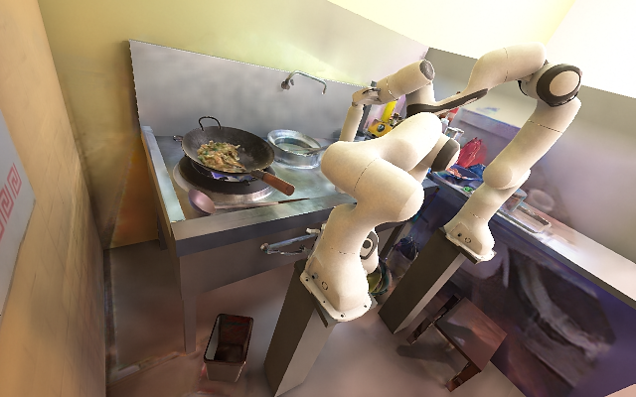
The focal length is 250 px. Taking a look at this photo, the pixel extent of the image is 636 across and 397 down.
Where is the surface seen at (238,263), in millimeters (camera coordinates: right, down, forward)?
(-286, 236, 887)

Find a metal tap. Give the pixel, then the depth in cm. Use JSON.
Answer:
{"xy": [285, 83], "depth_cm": 134.6}

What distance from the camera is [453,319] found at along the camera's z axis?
4.341 feet

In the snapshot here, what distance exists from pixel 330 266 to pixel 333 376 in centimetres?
86.6

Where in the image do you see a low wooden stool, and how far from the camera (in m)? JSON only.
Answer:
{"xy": [463, 332], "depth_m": 1.266}

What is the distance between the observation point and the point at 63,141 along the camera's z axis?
0.848 m

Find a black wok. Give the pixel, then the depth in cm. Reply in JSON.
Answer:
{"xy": [255, 150], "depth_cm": 113.5}

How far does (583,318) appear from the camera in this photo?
3.695 feet

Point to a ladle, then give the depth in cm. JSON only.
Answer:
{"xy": [201, 200], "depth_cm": 84.8}

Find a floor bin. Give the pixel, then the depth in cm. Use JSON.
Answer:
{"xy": [231, 328], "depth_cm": 111.0}

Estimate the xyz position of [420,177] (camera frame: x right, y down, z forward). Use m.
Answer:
(0.347, -0.072, 0.827)

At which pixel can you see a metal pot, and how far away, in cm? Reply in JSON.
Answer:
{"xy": [278, 138], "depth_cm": 142.8}

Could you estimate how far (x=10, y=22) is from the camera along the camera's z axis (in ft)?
1.778

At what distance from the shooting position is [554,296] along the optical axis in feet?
3.931

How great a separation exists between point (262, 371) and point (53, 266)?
2.975ft

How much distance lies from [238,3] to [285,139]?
65.8 centimetres

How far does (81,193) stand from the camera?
40.77 inches

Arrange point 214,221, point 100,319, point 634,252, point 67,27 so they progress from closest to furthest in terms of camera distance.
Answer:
point 214,221
point 67,27
point 100,319
point 634,252

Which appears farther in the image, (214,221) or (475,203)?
(475,203)

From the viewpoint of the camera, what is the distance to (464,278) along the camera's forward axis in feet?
4.993

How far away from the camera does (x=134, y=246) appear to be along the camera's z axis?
4.787 feet

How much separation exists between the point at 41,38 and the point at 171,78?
0.378 meters

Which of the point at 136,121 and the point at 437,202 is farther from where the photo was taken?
the point at 437,202
